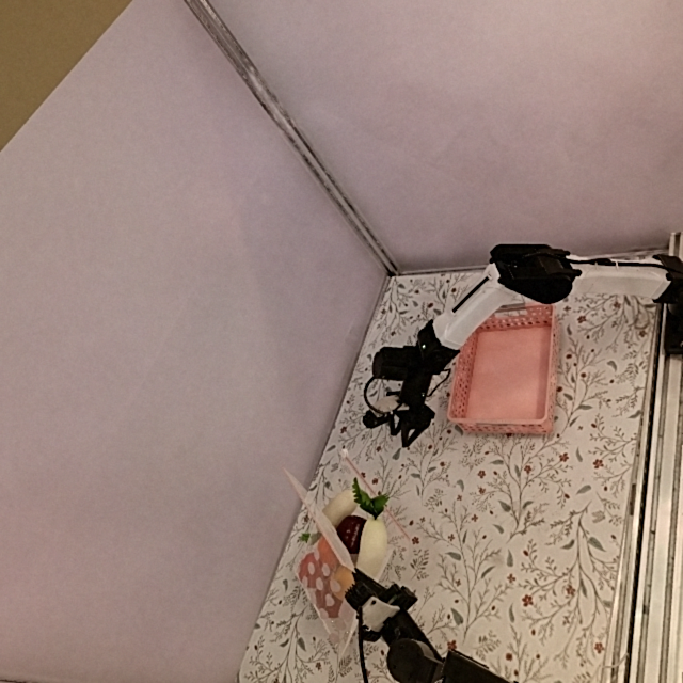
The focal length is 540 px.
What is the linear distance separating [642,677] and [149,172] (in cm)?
119.6

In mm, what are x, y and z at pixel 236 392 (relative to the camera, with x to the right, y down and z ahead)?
(-232, 112, 1197)

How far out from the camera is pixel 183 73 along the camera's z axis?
3.543 ft

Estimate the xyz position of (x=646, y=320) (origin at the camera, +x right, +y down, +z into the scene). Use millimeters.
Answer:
(642, -44, 1145)

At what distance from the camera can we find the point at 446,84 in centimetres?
108.6

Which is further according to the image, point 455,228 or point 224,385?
point 455,228

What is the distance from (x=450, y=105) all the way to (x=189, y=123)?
21.08 inches

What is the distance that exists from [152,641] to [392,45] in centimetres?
122.8

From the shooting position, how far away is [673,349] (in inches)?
41.61

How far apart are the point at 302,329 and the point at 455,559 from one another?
638 mm

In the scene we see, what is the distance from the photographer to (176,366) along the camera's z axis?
3.518ft

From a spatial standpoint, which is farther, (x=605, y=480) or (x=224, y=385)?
(x=224, y=385)

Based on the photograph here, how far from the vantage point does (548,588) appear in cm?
97.3

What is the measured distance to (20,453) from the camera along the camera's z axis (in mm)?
843

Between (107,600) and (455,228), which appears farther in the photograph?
(455,228)

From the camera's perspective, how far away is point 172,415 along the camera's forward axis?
1064 millimetres

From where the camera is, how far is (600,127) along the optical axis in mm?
1056
